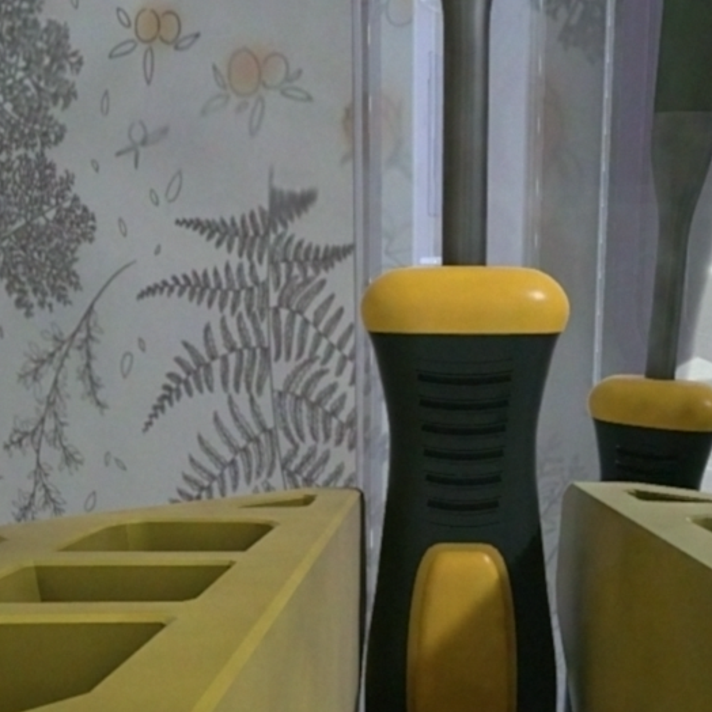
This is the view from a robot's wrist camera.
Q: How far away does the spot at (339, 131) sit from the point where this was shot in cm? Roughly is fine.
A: around 25 centimetres
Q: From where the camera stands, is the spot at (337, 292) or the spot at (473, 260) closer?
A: the spot at (473, 260)
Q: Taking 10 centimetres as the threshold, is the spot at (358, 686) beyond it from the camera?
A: no
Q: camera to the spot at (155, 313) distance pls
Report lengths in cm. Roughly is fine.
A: around 29 centimetres
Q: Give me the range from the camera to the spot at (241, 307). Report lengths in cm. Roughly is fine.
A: around 27 centimetres
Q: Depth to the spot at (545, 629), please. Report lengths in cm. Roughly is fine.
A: around 7 centimetres
